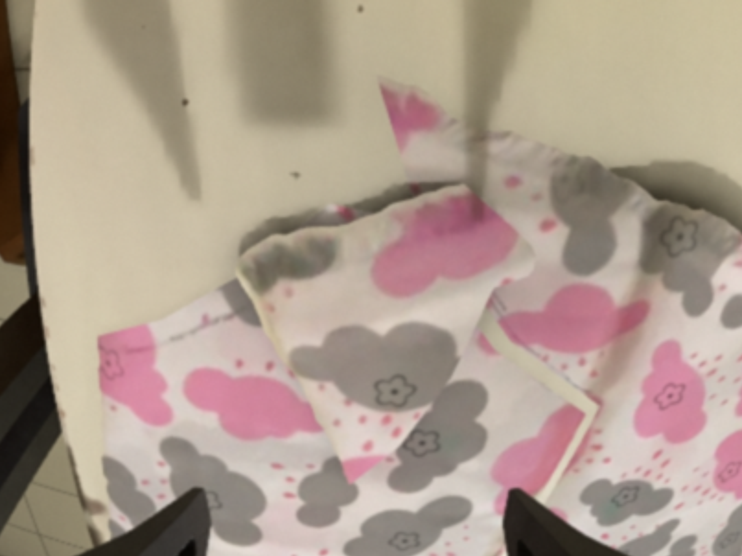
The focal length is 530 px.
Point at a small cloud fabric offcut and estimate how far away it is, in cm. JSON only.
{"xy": [424, 254], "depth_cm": 16.8}
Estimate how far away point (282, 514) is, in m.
0.221
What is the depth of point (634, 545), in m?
0.241
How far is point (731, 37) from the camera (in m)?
0.144
